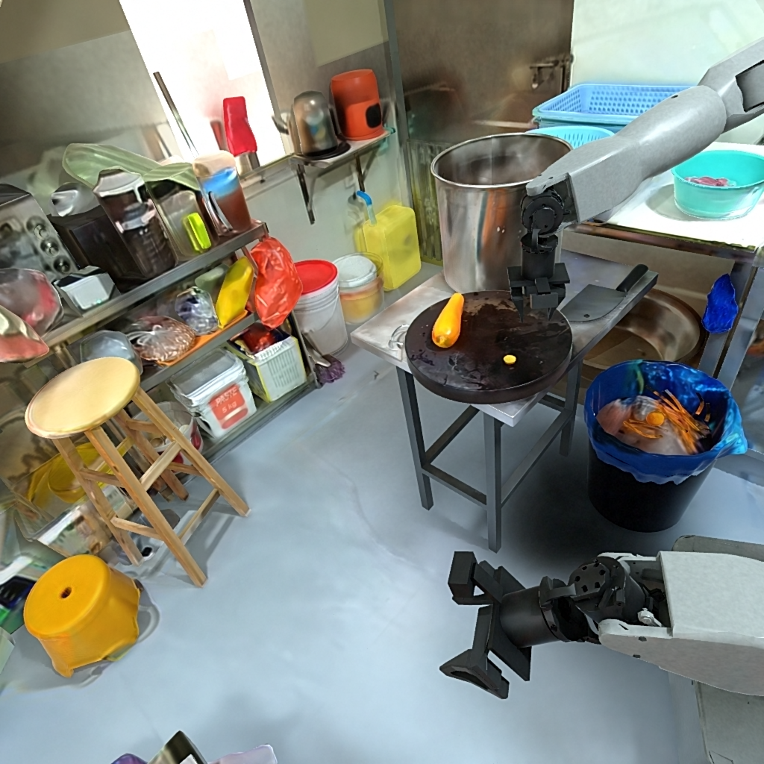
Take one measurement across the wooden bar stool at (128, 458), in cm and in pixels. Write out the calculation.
Actual size ≈ 60.0 cm
Opposite edges: (60, 373), (190, 536)
Size in pixels = √((190 - 60)² + (536 - 373)²) = 208 px
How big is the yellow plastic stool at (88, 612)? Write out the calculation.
Actual size ≈ 33.3 cm
Opposite edges: (55, 564), (120, 658)
Size in pixels = √((120 - 55)² + (658 - 564)²) = 114 px
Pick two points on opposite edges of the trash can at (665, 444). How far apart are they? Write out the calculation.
Actual size ≈ 48.9 cm
Opposite edges: (662, 360), (669, 528)
Size in pixels = √((669 - 662)² + (528 - 360)²) = 168 px
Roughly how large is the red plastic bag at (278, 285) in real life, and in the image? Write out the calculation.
Actual size ≈ 30.0 cm
Opposite edges: (273, 237), (282, 322)
Size in pixels = √((282 - 273)² + (322 - 237)²) = 85 px
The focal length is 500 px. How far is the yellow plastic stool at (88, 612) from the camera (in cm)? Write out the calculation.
Distance = focal length · actual size / size in pixels = 500 · 33.3 / 114 = 146.1 cm
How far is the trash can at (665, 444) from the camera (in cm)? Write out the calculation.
Distance = focal length · actual size / size in pixels = 500 · 48.9 / 168 = 145.5 cm
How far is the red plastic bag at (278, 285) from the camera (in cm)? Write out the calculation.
Distance = focal length · actual size / size in pixels = 500 · 30.0 / 85 = 176.5 cm
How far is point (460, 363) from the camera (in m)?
1.027
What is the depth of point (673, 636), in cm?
44.1
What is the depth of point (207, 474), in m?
1.583
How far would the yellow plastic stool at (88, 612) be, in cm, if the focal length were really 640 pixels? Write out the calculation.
Distance = focal length · actual size / size in pixels = 640 · 33.3 / 114 = 186.9 cm
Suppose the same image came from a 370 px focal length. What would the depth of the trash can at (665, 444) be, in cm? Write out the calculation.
Distance = focal length · actual size / size in pixels = 370 · 48.9 / 168 = 107.7 cm
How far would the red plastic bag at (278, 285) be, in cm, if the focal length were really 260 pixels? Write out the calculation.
Distance = focal length · actual size / size in pixels = 260 · 30.0 / 85 = 91.8 cm
